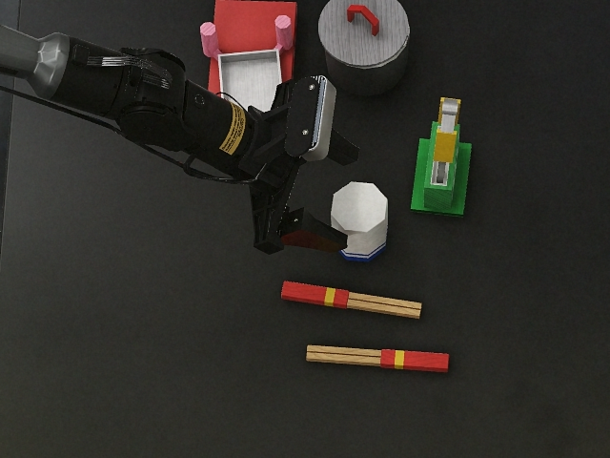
depth reading for the chopstick pot at pixel (366, 223):
2.01 metres
depth reading for the chopsticks at pixel (418, 362):
2.01 metres
depth reading for the bucket at pixel (364, 82):
2.11 metres
depth reading for the grey lid at pixel (374, 31):
2.09 metres
depth reading for the surface at (541, 49):
2.16 metres
depth reading for the surface at (381, 410):
2.00 metres
